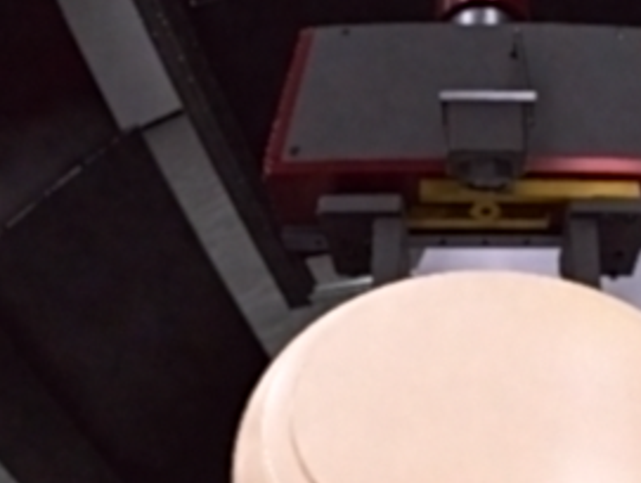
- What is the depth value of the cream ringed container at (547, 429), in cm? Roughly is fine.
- 11 cm
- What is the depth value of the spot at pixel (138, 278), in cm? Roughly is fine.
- 41 cm
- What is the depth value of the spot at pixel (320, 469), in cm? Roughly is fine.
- 11 cm
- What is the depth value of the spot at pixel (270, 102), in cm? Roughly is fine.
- 166 cm
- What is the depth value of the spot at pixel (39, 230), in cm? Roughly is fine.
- 35 cm
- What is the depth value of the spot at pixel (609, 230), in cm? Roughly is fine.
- 21 cm
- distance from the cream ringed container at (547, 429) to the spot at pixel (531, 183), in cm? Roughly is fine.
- 12 cm
